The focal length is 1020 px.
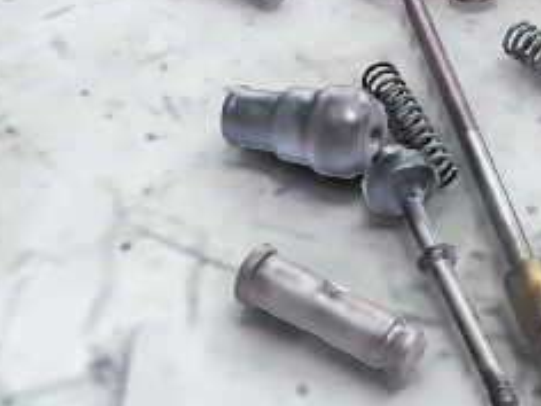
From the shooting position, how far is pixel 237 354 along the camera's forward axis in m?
0.132

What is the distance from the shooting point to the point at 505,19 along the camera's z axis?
0.576 feet

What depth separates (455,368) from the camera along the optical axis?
0.412ft

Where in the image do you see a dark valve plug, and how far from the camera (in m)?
[345, 138], 0.143 m

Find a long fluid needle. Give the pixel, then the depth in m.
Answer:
[539, 301], 0.122 m

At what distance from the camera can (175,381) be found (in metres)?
0.130

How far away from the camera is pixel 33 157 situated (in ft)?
0.545

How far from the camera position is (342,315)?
0.125 m

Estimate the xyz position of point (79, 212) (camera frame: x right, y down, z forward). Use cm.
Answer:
(-2.9, 0.2, 15.5)

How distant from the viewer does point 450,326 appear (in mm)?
130

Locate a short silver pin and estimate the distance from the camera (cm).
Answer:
[301,299], 12.8 cm

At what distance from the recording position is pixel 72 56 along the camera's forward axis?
0.184m

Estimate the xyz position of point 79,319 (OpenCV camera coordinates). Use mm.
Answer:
(-26, 16, 140)
